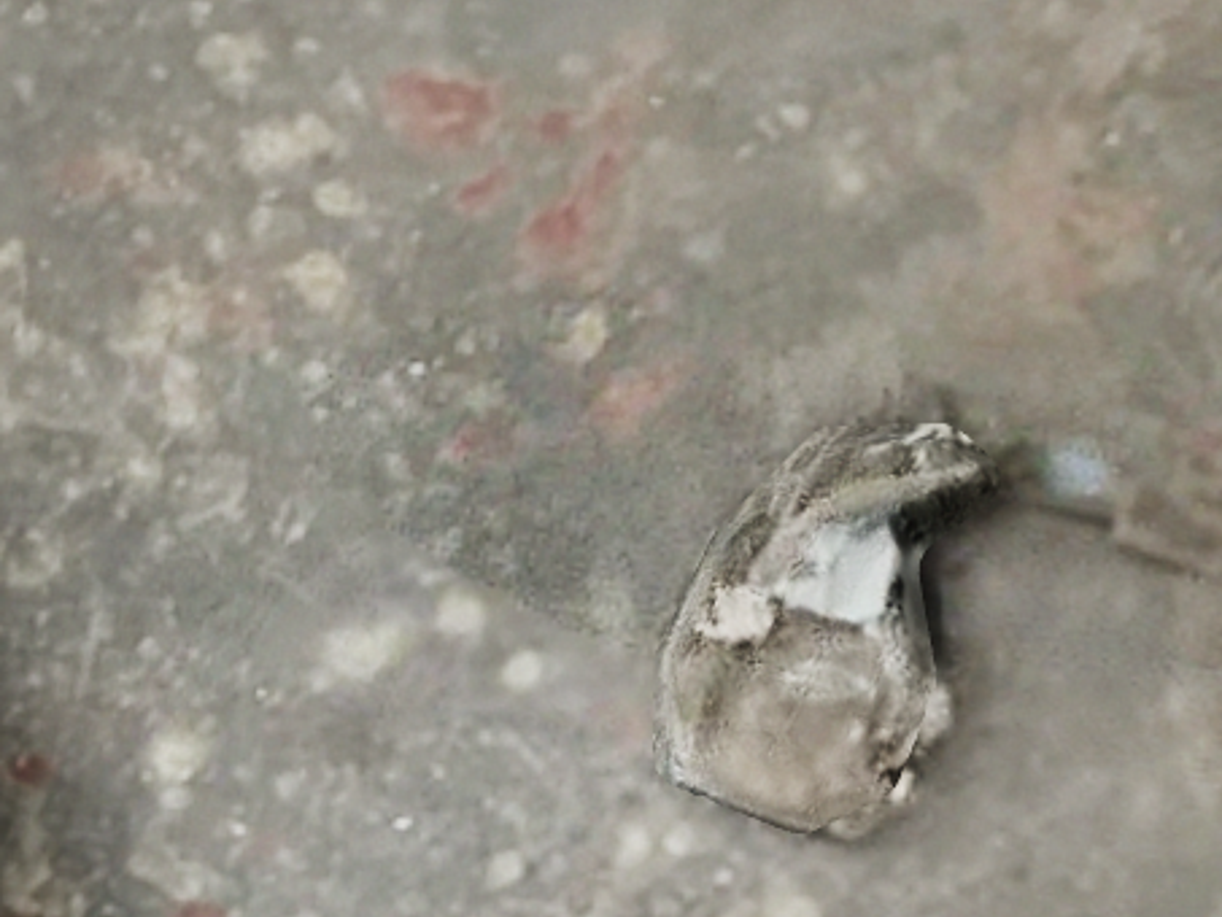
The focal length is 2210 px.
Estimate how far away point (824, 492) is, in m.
0.566
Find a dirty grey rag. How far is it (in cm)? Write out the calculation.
Location: (832, 643)
Edge pixels: (739, 811), (893, 426)
Span in pixels = sqrt((893 - 739)^2 + (811 - 426)^2) = 415 px
Real span ≈ 10.6 cm
Depth = focal length * real span / span in pixels = 2210 * 10.6 / 415 = 56.4 cm
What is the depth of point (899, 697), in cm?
55.9
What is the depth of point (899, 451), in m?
0.565
